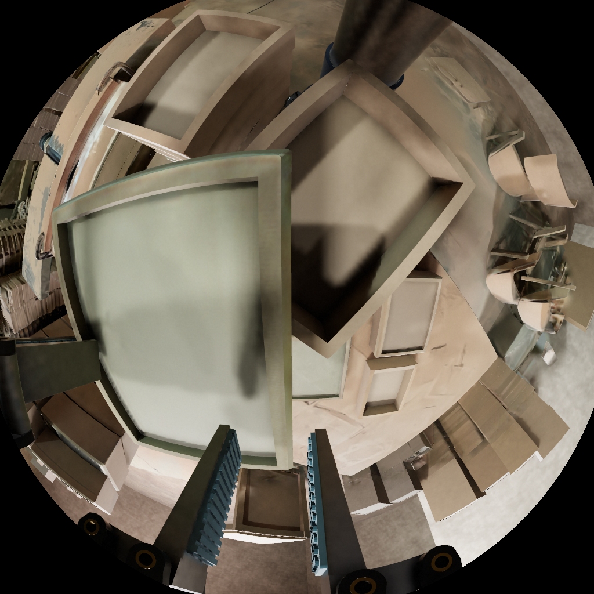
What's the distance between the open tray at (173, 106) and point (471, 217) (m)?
1.676
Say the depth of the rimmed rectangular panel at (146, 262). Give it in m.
0.075
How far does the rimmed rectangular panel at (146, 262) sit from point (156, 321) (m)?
0.027
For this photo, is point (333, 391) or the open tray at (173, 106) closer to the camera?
open tray at (173, 106)
